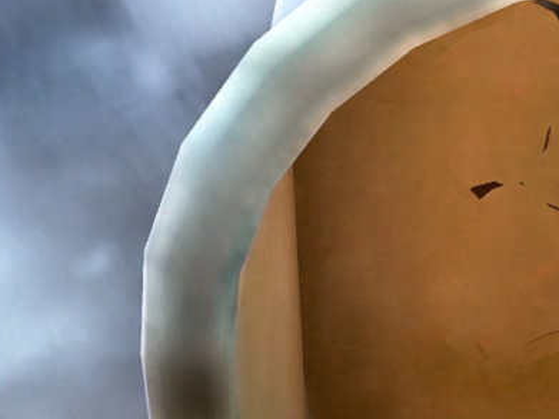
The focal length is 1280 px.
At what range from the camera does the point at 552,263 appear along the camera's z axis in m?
0.193

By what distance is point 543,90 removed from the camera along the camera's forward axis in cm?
18.0

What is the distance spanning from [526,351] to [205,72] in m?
0.067

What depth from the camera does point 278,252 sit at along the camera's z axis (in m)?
0.154

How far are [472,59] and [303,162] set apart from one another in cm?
2.8

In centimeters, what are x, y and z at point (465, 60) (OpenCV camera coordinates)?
(2.6, -2.1, 17.7)

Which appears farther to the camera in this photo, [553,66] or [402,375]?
[402,375]

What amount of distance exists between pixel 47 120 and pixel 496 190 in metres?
0.070

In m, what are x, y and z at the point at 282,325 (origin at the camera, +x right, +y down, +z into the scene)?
(0.000, 0.014, 0.159)

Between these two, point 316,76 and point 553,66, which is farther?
point 553,66

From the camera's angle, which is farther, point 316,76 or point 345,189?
point 345,189

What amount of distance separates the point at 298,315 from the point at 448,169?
3.1 centimetres

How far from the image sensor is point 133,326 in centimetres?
22.3

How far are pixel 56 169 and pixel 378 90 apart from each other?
56mm

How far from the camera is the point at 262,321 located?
0.432 ft

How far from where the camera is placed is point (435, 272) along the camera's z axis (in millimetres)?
193

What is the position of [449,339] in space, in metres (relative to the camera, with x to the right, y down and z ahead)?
(0.026, 0.020, 0.199)

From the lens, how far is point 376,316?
0.196 m

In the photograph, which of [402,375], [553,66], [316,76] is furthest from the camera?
[402,375]

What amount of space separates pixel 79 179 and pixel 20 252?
1.6 cm

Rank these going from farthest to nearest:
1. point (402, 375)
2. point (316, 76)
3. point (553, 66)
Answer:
point (402, 375), point (553, 66), point (316, 76)

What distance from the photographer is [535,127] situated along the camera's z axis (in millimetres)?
182

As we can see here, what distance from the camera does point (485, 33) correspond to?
17.6cm
